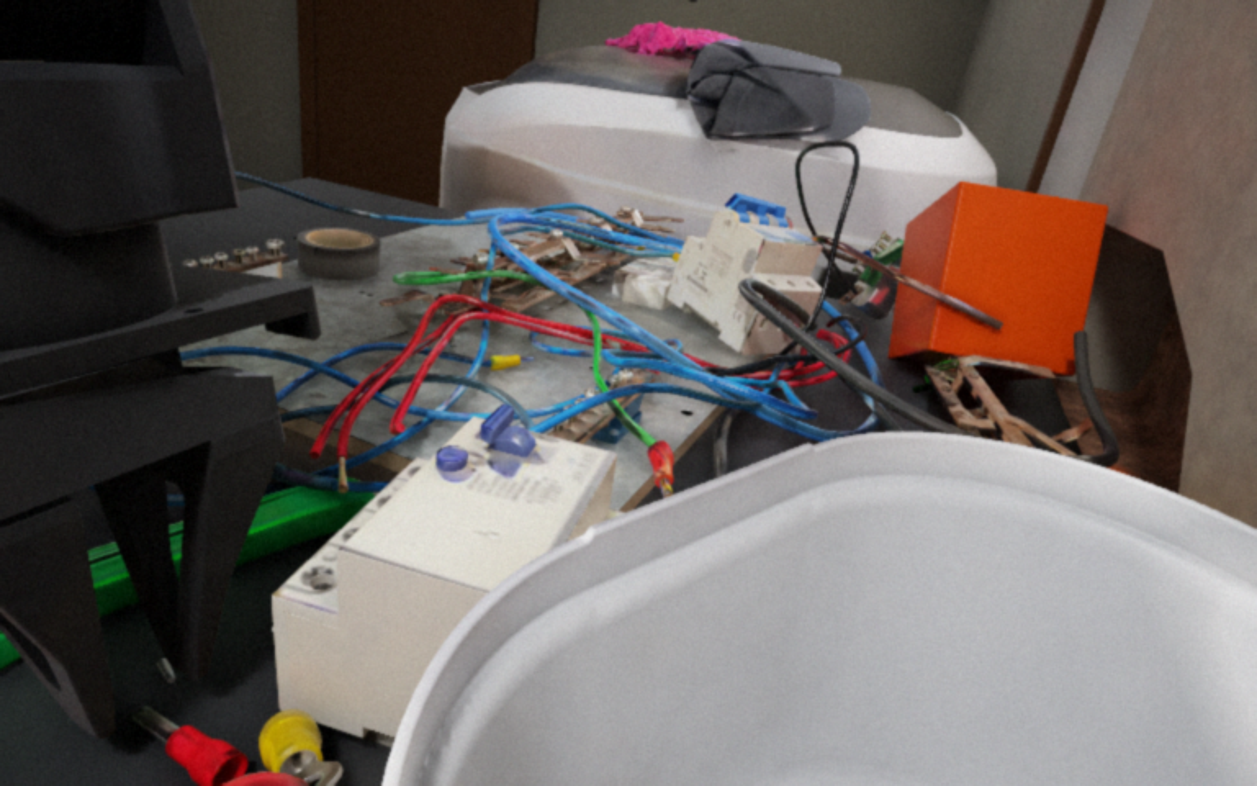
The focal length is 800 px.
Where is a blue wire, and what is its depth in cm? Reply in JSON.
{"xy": [737, 385], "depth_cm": 27.2}
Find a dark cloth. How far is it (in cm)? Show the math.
Pixel: (770, 108)
Endpoints: (686, 89), (865, 92)
Apparent size = sqrt((865 - 686)^2 + (92 - 89)^2) = 179 px
Real size: about 16.5 cm
Distance from the camera = focal length * real size / apparent size = 800 * 16.5 / 179 = 73.7 cm
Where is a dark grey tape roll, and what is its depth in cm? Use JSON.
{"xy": [357, 251], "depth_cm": 51.0}
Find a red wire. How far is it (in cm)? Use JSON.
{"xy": [439, 346], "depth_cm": 37.4}
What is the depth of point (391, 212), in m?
0.717
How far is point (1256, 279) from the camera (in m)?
0.283
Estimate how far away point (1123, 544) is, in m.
0.186
